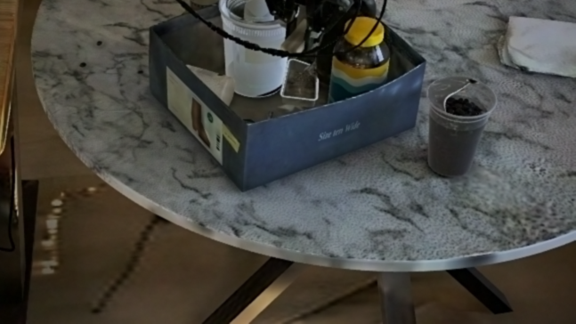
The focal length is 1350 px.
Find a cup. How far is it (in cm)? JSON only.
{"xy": [461, 150], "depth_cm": 185.2}
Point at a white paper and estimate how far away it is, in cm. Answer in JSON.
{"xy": [551, 56], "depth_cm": 212.1}
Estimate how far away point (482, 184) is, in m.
1.879
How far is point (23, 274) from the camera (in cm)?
253.7
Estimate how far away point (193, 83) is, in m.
1.872
